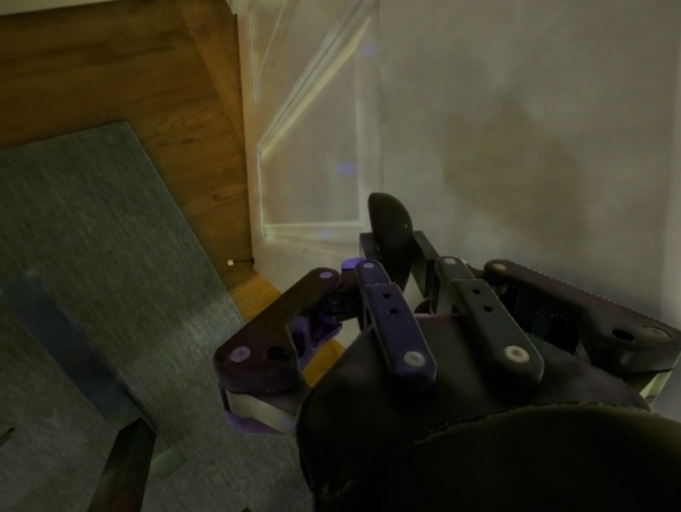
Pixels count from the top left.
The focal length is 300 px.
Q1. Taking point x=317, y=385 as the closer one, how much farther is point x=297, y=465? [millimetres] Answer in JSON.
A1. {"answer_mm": 1082}

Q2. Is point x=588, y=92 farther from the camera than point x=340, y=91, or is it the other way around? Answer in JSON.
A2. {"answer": "point x=340, y=91"}

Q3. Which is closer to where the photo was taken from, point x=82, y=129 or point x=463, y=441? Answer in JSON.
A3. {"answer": "point x=463, y=441"}

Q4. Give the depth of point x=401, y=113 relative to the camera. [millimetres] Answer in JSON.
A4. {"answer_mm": 222}

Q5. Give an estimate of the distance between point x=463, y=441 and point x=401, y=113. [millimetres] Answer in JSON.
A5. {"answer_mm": 227}

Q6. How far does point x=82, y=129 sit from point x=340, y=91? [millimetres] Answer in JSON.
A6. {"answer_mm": 876}

